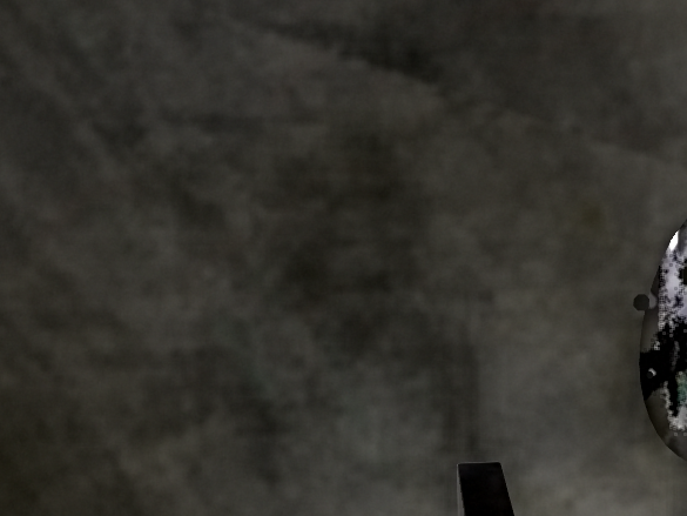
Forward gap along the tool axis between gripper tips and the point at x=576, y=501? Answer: around 0.019 m
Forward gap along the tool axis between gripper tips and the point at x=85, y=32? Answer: around 0.020 m
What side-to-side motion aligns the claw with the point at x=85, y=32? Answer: left by 0.082 m
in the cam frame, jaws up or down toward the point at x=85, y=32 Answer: up
